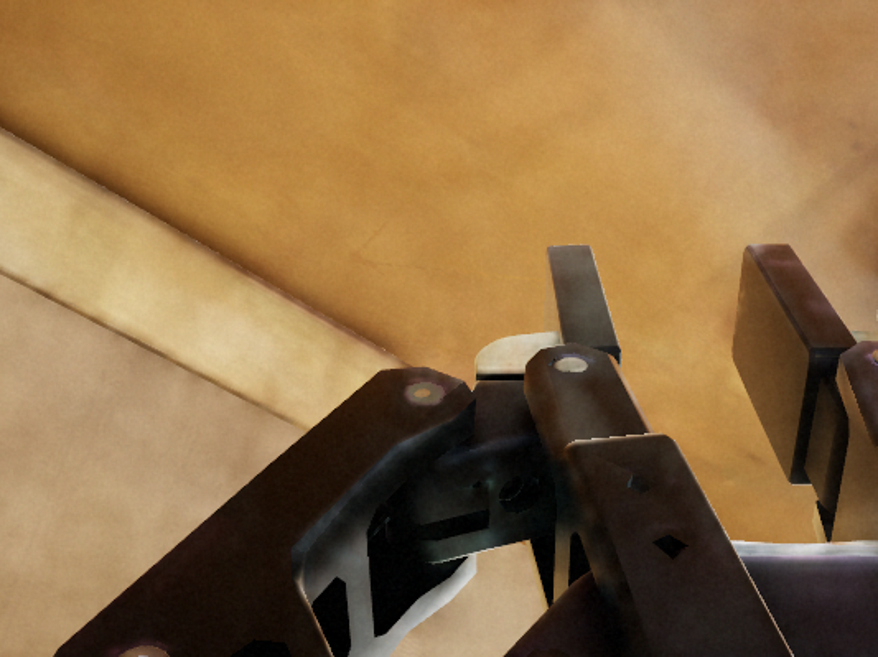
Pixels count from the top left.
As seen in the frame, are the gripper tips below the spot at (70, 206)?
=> Yes.
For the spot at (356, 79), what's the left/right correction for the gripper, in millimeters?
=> Left: 62 millimeters.
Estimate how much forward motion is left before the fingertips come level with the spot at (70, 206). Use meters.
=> Around 0.112 meters.
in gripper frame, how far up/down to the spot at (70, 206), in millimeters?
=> Down: 27 millimeters.
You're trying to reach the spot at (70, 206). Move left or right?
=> Left.
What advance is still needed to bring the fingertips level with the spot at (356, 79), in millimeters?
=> Around 120 millimeters.
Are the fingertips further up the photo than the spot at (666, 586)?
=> Yes.
